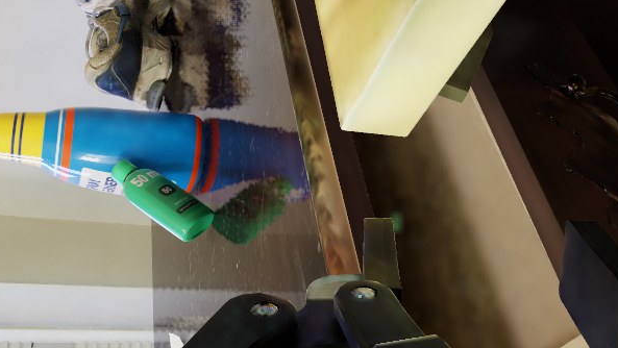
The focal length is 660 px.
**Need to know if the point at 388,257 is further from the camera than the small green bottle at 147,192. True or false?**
False.

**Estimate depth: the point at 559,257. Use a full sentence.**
Measured from the camera, the point at 559,257 is 25.3 cm away.

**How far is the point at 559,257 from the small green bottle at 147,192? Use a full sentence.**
The estimated distance from the small green bottle at 147,192 to the point at 559,257 is 38.7 cm.

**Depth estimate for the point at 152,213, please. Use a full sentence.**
The image puts the point at 152,213 at a depth of 55.7 cm.

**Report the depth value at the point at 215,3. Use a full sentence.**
From where the picture was taken, the point at 215,3 is about 65.4 cm away.

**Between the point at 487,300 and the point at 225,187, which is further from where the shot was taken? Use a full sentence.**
In terms of distance to the camera, between the point at 225,187 and the point at 487,300 the larger belongs to the point at 225,187.

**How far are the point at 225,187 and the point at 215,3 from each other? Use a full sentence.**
The distance from the point at 225,187 to the point at 215,3 is 20.9 cm.

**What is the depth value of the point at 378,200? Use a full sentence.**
The camera depth at the point at 378,200 is 54.8 cm.

